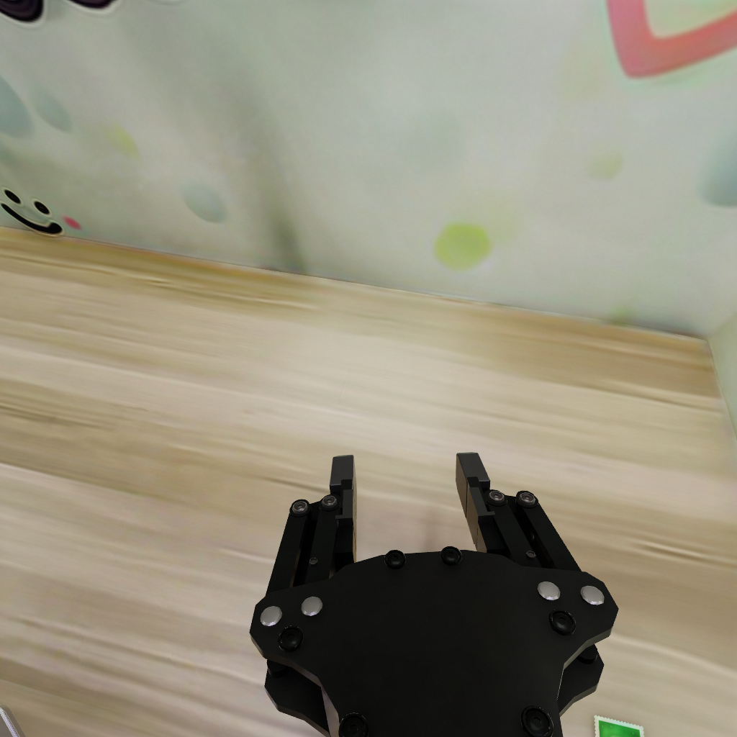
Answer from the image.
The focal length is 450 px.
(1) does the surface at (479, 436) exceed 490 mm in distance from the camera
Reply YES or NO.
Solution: NO
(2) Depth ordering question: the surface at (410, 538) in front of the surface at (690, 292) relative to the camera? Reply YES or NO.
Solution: YES
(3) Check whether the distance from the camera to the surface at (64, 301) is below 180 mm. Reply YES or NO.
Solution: NO
